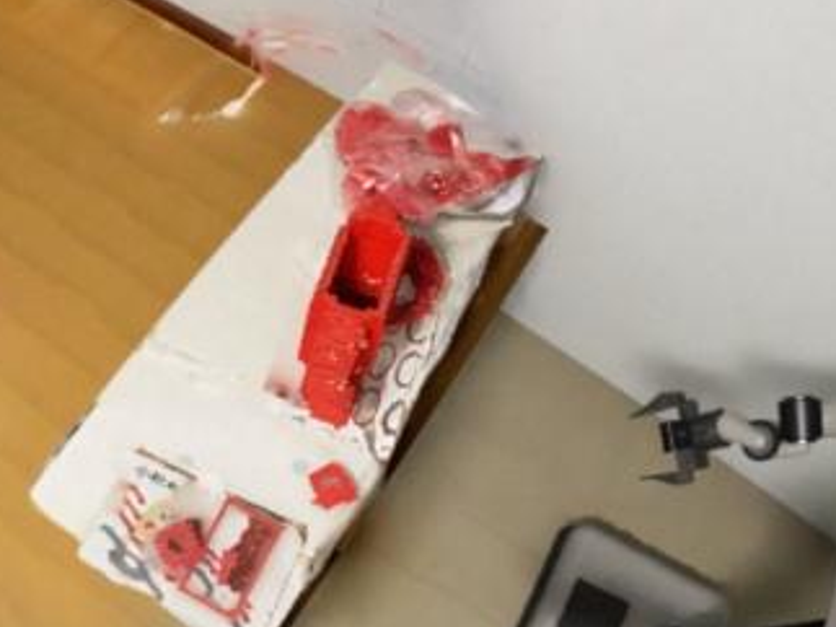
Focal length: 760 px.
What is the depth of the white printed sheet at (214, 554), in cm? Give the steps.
Physical size ≈ 29.2 cm
Edge pixels: (109, 492), (292, 601)
Apparent size = sqrt((292 - 109)^2 + (601 - 492)^2) = 213 px
Distance = focal length * physical size / apparent size = 760 * 29.2 / 213 = 104.2 cm
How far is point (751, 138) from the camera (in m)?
1.198
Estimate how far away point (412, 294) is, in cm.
119.1
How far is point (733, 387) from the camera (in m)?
1.764
